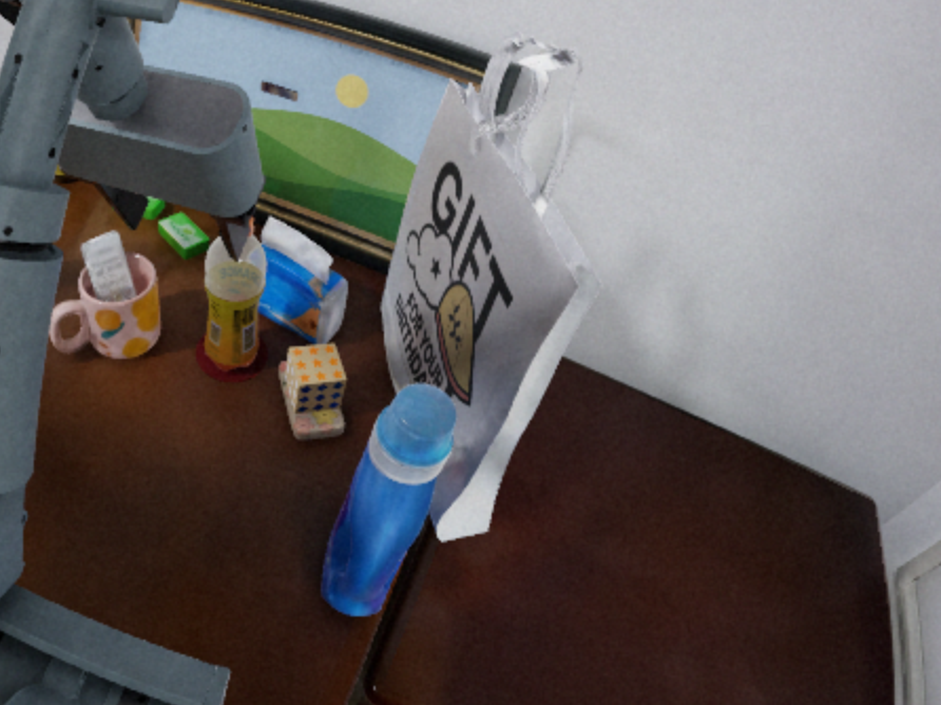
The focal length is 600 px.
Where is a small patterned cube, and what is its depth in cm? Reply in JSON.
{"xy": [306, 370], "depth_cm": 65.2}
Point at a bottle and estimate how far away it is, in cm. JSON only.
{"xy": [224, 315], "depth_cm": 64.5}
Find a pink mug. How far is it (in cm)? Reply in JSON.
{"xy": [121, 324], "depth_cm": 64.0}
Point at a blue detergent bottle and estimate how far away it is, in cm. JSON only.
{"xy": [368, 545], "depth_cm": 45.2}
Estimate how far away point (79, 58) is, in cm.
17.7
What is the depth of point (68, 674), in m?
0.214
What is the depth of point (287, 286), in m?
0.758
